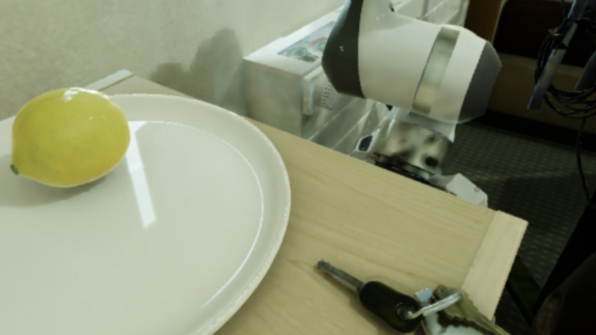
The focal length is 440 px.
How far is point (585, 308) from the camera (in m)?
0.303
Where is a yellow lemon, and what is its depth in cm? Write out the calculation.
Position in the image: (87, 140)
Opposite edges: (69, 186), (72, 87)
Size in pixels = sqrt((72 - 69)^2 + (186 - 87)^2) = 99 px
Physical size ≈ 6.5 cm
Distance = focal length * physical size / size in pixels = 440 * 6.5 / 99 = 28.9 cm
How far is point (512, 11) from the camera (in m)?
1.449
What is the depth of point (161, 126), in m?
0.367
